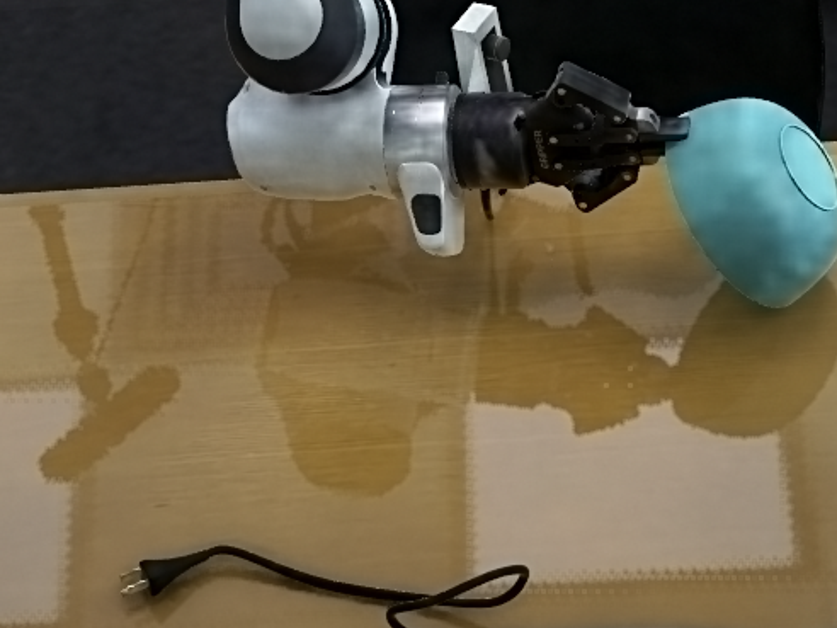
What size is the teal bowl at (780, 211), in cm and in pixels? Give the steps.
Real size: about 16.0 cm
Edge pixels: (713, 102), (807, 290)
Size in the image = sqrt((807 - 713)^2 + (290 - 102)^2) = 210 px
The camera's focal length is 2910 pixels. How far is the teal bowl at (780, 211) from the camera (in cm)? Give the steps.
Depth = focal length * real size / size in the image = 2910 * 16.0 / 210 = 221.7 cm
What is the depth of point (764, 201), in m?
2.17
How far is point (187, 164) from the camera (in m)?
3.64
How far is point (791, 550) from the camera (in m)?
2.08
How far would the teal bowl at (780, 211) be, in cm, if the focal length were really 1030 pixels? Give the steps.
Depth = focal length * real size / size in the image = 1030 * 16.0 / 210 = 78.5 cm
